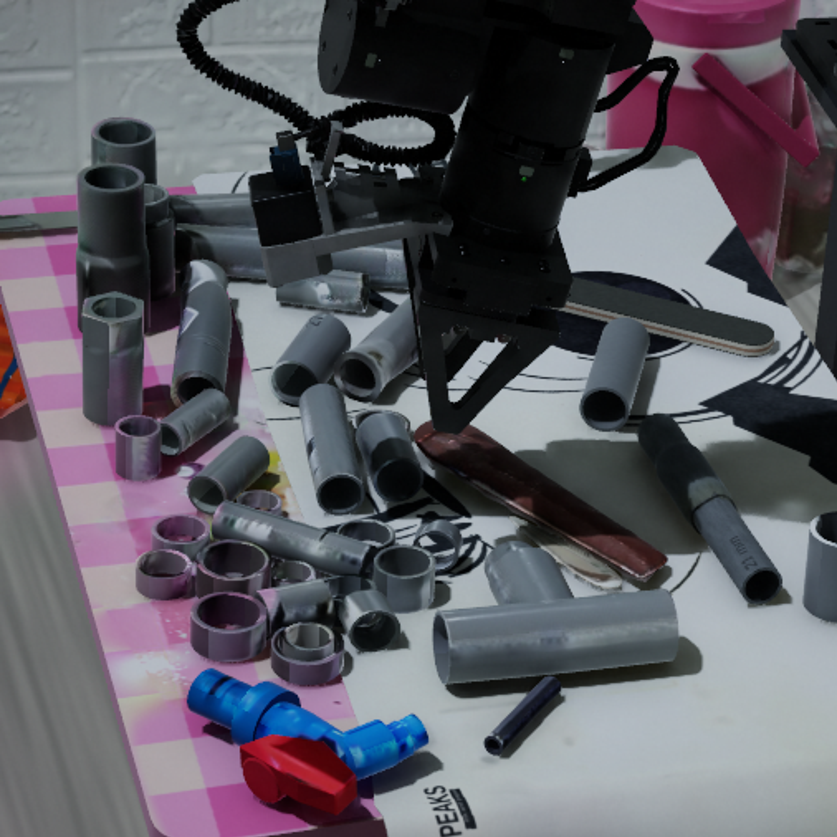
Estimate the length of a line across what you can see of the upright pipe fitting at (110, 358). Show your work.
Physical size ≈ 3.1 cm
Edge pixels: (82, 358), (143, 358)
Size in pixels = 143 − 82 = 61 px
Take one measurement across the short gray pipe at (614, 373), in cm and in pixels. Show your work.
Physical size ≈ 2.6 cm
Edge pixels: (591, 367), (638, 381)
Size in pixels = √((638 − 591)² + (381 − 367)²) = 49 px
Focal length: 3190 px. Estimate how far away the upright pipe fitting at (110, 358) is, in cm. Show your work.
Depth = focal length × physical size ÷ size in pixels = 3190 × 3.1 ÷ 61 = 162.1 cm
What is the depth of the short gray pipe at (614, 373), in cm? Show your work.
Depth = focal length × physical size ÷ size in pixels = 3190 × 2.6 ÷ 49 = 169.3 cm
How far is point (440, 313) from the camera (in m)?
1.458
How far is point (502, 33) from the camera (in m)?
1.428
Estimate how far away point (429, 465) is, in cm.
162.3
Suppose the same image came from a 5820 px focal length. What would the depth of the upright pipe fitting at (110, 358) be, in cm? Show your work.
Depth = focal length × physical size ÷ size in pixels = 5820 × 3.1 ÷ 61 = 295.8 cm
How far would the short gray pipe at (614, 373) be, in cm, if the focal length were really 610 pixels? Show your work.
Depth = focal length × physical size ÷ size in pixels = 610 × 2.6 ÷ 49 = 32.4 cm
